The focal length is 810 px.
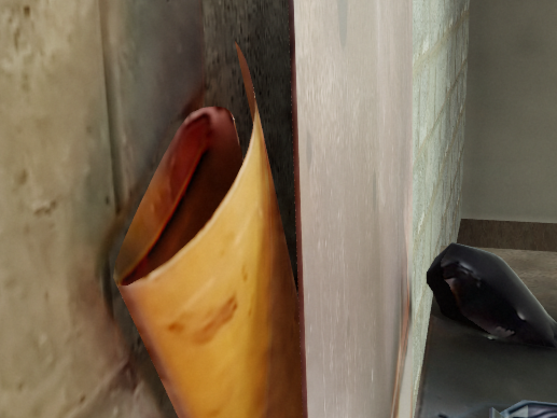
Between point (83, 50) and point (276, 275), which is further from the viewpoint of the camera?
point (276, 275)

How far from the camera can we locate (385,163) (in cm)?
87.5

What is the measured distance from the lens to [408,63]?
48.88 inches

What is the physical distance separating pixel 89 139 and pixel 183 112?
108 millimetres

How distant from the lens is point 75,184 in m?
0.34

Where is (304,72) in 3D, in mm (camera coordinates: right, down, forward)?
(13, -70, 416)

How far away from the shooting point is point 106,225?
36.6 cm

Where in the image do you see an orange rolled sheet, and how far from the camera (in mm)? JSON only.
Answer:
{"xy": [223, 367], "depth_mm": 413}

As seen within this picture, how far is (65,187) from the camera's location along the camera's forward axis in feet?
1.08

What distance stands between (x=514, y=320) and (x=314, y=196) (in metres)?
0.76

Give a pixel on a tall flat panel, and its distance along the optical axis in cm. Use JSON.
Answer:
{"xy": [368, 274], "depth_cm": 73.5}

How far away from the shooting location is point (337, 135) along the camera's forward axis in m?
0.53

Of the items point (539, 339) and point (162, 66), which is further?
point (539, 339)

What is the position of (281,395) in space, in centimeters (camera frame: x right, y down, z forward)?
(0.2, 11.2, 49.0)

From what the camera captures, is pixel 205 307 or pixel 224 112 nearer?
pixel 205 307

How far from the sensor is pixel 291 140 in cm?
68.2

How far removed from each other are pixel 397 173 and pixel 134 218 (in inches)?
27.72

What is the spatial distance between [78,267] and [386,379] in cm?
64.9

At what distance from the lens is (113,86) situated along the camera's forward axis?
36.6 centimetres
